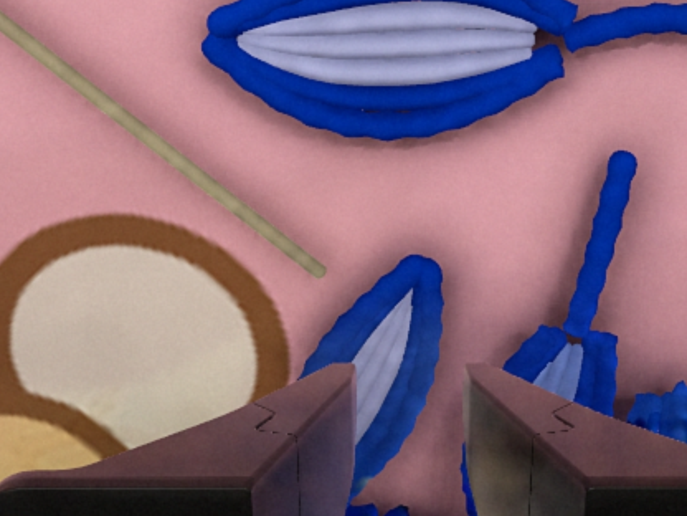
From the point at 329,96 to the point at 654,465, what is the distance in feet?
0.383

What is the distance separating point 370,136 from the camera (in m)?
0.207

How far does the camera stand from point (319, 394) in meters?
0.147

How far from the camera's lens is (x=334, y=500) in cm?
15.0

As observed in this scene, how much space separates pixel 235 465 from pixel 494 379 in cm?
5.9

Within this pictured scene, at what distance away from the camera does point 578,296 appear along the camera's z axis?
0.710 feet

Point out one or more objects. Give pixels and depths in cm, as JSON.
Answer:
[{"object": "blue petal", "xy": [592, 369], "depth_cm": 22.0}]

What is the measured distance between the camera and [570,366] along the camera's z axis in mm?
222

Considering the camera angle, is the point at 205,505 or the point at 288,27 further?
the point at 288,27

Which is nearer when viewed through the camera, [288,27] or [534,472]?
[534,472]

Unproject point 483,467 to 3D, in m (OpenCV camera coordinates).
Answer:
(0.021, 0.031, 0.152)

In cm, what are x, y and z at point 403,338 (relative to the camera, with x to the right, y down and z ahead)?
(1.4, 1.8, 22.8)

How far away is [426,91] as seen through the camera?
201mm

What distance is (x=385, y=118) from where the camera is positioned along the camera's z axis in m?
0.204

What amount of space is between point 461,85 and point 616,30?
3.2cm

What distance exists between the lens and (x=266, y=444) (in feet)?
0.386

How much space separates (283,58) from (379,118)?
0.89 inches
